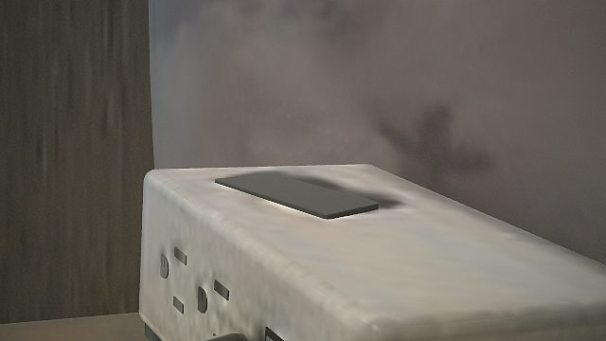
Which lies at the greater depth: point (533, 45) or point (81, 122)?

point (81, 122)

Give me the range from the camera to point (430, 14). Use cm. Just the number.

34.0

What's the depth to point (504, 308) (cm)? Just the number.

22.6

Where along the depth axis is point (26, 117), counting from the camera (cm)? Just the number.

155.6

